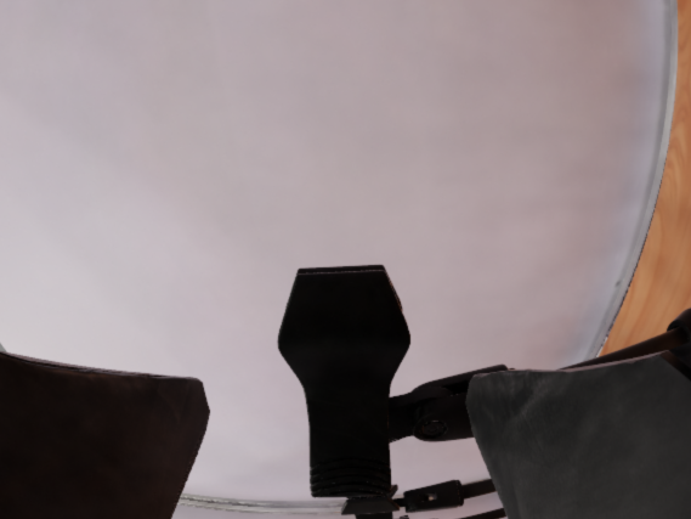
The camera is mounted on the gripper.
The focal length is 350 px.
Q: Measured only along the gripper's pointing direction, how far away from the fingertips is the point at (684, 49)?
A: 13.8 cm
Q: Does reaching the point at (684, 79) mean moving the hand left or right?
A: right
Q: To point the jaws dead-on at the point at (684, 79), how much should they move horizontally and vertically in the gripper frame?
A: right: 29.1 cm, up: 13.2 cm
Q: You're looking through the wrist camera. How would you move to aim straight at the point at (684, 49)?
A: right: 28.8 cm, up: 15.8 cm
